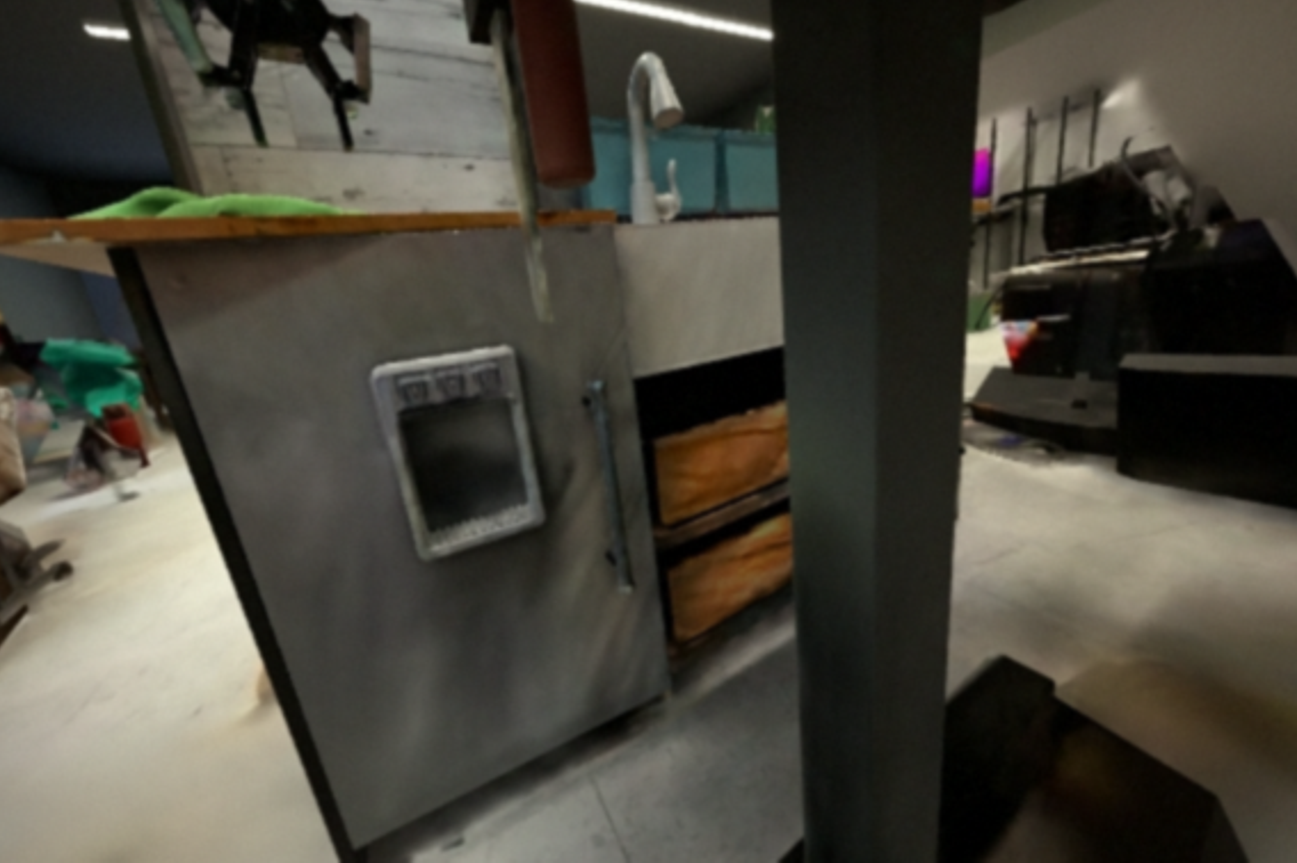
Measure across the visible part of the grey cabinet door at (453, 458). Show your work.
Actual size ≈ 50.8 cm
Opposite edges: (372, 235), (559, 746)
Size in pixels = √((559 - 372)² + (746 - 235)²) = 544 px
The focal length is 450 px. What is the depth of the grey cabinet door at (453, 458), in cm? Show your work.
Depth = focal length · actual size / size in pixels = 450 · 50.8 / 544 = 42.0 cm
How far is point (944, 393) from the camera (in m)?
0.218
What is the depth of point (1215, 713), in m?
0.468
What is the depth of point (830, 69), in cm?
17.6
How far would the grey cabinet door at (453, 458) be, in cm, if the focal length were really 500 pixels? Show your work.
Depth = focal length · actual size / size in pixels = 500 · 50.8 / 544 = 46.7 cm
